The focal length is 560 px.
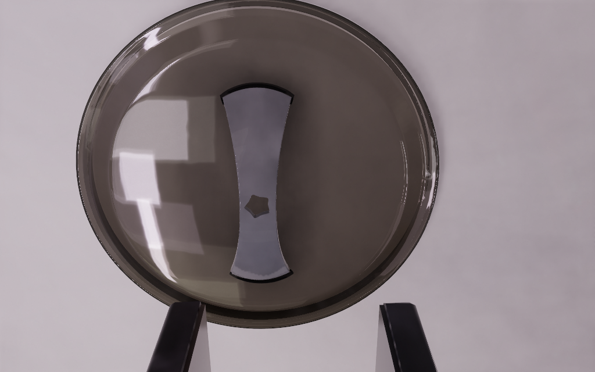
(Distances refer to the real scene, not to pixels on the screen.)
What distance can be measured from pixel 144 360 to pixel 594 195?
0.171m

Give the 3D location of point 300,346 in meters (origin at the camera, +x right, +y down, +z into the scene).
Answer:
(0.001, 0.060, 0.211)

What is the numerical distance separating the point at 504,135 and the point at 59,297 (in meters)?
0.162

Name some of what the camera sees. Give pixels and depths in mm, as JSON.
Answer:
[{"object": "lid", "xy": [210, 121], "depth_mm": 161}]

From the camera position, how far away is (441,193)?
186 millimetres

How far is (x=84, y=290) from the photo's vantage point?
0.198m

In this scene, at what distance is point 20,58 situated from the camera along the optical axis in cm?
16.3

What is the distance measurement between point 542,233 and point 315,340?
0.295 ft

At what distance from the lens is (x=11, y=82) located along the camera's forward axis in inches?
6.54

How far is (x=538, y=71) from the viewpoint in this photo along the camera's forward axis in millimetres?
170

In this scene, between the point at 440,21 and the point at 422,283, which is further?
the point at 422,283

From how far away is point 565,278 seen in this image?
0.202 meters

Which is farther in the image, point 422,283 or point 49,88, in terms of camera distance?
point 422,283

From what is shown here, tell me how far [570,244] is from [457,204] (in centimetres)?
4.5

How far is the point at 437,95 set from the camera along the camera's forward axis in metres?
0.172

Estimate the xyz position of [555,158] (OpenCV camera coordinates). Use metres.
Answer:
(0.084, -0.009, 0.182)

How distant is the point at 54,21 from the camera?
0.522ft

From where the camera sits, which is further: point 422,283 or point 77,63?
point 422,283
